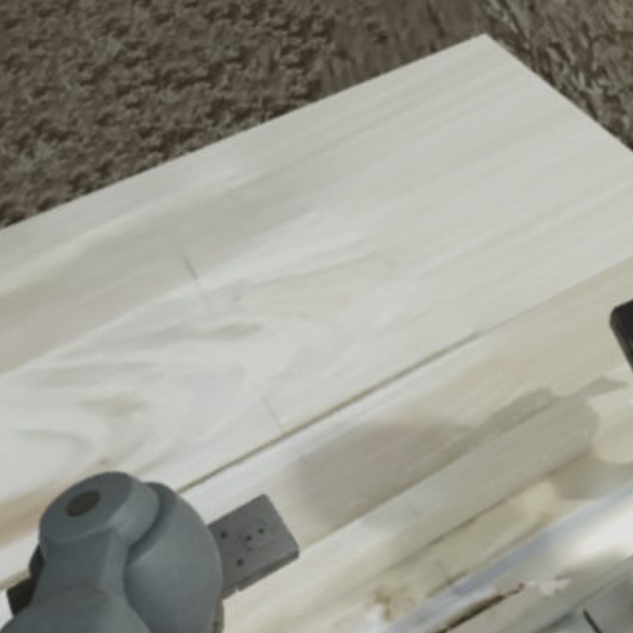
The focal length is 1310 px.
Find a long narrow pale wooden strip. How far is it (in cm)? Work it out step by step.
Pixel: (338, 577)
Endpoints: (437, 472), (465, 520)
Size in the image = √((465 − 437)² + (520 − 472)²) = 56 px
Physical size ≈ 4.5 cm
Depth = focal length × physical size / size in the image = 1310 × 4.5 / 56 = 105.3 cm
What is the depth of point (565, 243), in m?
1.213
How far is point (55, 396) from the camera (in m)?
1.217
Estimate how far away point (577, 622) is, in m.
1.014
